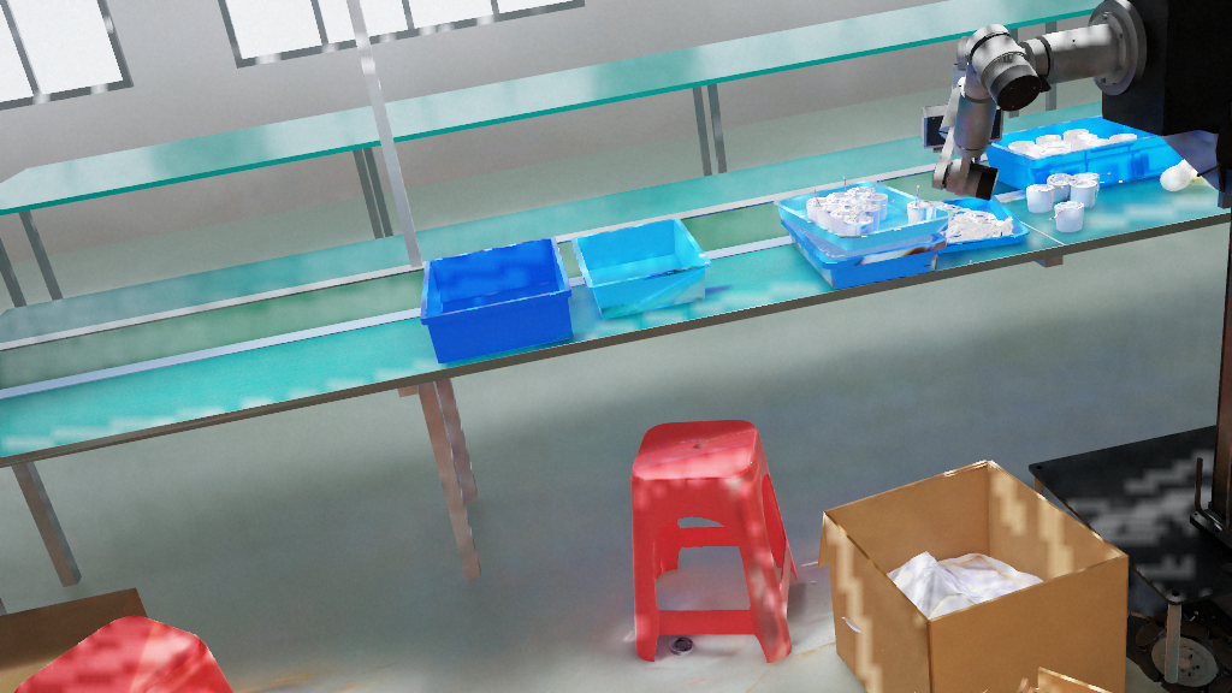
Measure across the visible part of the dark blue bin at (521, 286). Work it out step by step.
Real size ~ 31.2 cm
Edge pixels: (419, 315), (570, 285)
Size in the image = sqrt((570 - 419)**2 + (315 - 285)**2) = 154 px
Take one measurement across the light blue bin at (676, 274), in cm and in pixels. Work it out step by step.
Real size ~ 27.0 cm
Edge pixels: (583, 279), (705, 255)
Size in the image = sqrt((705 - 583)**2 + (279 - 255)**2) = 124 px
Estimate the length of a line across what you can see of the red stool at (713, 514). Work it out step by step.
Real size ~ 46.4 cm
Edge pixels: (710, 421), (717, 634)
Size in the image = sqrt((717 - 710)**2 + (634 - 421)**2) = 213 px
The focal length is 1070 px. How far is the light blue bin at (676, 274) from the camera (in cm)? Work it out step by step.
Depth = focal length * real size / size in the image = 1070 * 27.0 / 124 = 233.0 cm
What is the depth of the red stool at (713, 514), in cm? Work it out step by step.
Depth = focal length * real size / size in the image = 1070 * 46.4 / 213 = 233.1 cm
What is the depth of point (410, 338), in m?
2.375
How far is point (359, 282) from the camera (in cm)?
283.8
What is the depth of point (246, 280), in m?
3.019
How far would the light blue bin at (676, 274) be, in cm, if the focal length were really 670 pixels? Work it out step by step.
Depth = focal length * real size / size in the image = 670 * 27.0 / 124 = 145.9 cm
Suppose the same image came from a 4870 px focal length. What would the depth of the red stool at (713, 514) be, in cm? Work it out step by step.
Depth = focal length * real size / size in the image = 4870 * 46.4 / 213 = 1060.9 cm
